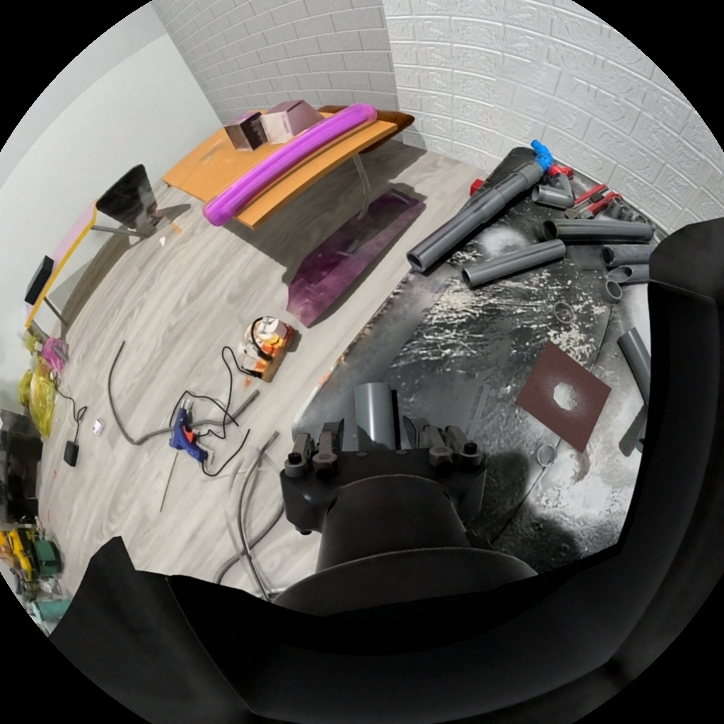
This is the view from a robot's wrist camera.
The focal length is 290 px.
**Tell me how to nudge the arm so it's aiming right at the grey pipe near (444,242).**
Right 3 inches / up 7 inches

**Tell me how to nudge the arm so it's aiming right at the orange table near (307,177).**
Left 4 inches / up 13 inches

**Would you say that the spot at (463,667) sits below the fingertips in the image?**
Yes

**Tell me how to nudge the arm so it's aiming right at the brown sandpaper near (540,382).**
Right 7 inches / up 1 inch

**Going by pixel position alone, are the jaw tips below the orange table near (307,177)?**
Yes

